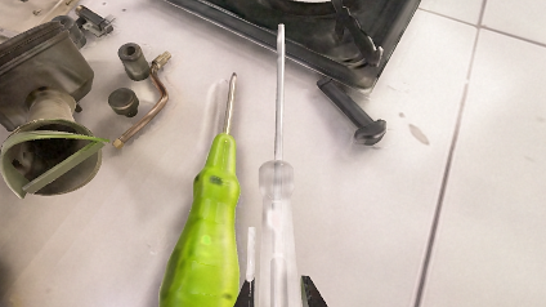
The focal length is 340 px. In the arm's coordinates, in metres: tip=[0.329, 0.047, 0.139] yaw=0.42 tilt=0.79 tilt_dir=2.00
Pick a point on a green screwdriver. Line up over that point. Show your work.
Green screwdriver: pixel (206, 259)
Going straight down, the gripper lands at: (271, 293)
Offset right in the image ≈ -0.033 m
Offset up in the image ≈ 0.012 m
Image right, in the arm's axes = (cos(yaw), sin(yaw)) = (cos(0.42), sin(0.42)) = (0.913, 0.408)
Image up, in the arm's axes = (-sin(yaw), cos(yaw)) = (-0.408, 0.913)
Move = offset right · image right + offset up · image up = -0.033 · (0.913, 0.408) + 0.012 · (-0.408, 0.913) = (-0.035, -0.003) m
Target = tip + move = (0.329, 0.047) + (-0.035, -0.003) = (0.294, 0.044) m
Distance to move = √((-0.035)² + (-0.003)²) = 0.035 m
Lined up before the move (within 0.02 m)? 0.035 ≥ 0.02, so no
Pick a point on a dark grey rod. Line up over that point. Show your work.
Dark grey rod: pixel (365, 134)
Going straight down, the gripper lands at: (271, 293)
Offset right in the image ≈ 0.062 m
Offset up in the image ≈ 0.090 m
Image right, in the arm's axes = (cos(yaw), sin(yaw)) = (cos(0.42), sin(0.42)) = (0.913, 0.408)
Image up, in the arm's axes = (-sin(yaw), cos(yaw)) = (-0.408, 0.913)
Move = offset right · image right + offset up · image up = 0.062 · (0.913, 0.408) + 0.090 · (-0.408, 0.913) = (0.020, 0.107) m
Target = tip + move = (0.329, 0.047) + (0.020, 0.107) = (0.349, 0.154) m
Distance to move = √(0.020² + 0.107²) = 0.109 m
Lined up before the move (within 0.02 m)? 0.109 ≥ 0.02, so no
